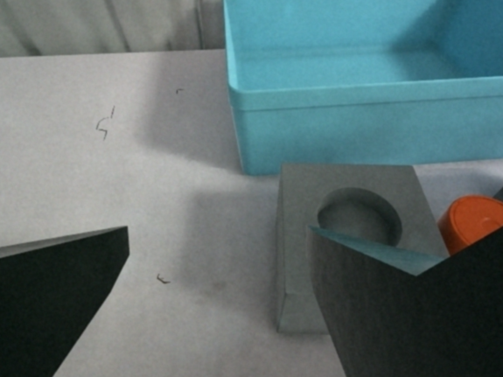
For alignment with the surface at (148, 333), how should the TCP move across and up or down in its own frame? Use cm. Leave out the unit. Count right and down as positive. [-6.2, 10.4]
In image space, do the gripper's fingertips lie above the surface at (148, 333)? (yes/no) yes
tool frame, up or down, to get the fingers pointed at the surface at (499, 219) down
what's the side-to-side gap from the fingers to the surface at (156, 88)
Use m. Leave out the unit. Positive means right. -0.120
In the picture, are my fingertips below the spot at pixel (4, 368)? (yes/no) no
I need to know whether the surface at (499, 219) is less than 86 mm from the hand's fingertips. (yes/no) no
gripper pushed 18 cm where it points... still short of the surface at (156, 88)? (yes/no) yes
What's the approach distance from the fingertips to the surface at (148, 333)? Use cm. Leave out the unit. 9.5
